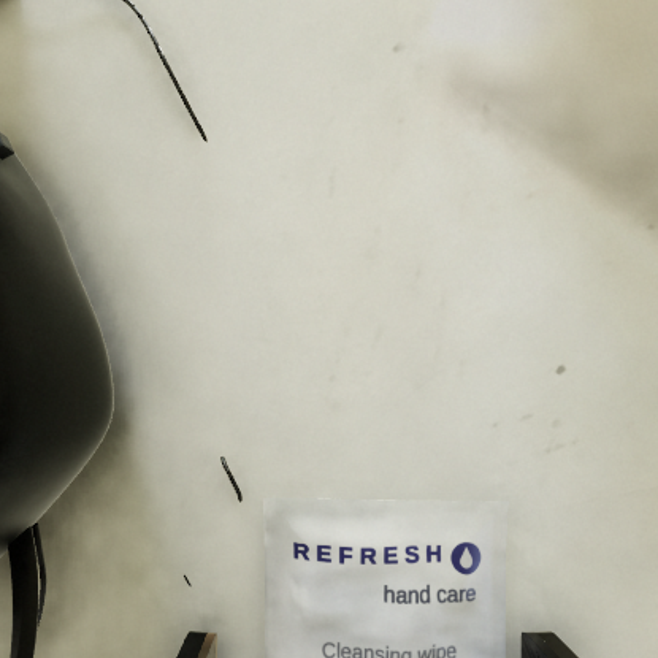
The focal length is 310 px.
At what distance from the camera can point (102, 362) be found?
0.224 feet

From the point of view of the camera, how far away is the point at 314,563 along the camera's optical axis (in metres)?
0.07

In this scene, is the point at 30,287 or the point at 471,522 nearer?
the point at 30,287

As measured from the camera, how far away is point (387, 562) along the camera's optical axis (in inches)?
2.81

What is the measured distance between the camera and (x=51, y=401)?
5.1cm

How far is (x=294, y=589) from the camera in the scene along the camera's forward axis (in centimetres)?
6.9

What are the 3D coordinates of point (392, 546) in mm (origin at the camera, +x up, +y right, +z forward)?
(-59, 16, 73)

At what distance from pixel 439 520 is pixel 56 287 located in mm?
105

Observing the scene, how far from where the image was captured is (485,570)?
0.245ft

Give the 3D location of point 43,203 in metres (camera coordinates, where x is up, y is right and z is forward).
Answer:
(0.027, -0.068, 0.076)

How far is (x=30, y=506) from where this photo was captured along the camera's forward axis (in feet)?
0.17

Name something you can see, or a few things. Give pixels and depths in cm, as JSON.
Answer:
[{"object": "small white packet", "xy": [403, 595], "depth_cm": 7.0}]

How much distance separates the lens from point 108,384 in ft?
0.23

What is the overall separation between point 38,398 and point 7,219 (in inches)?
1.33

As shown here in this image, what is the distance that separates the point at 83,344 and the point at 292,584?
0.08 metres
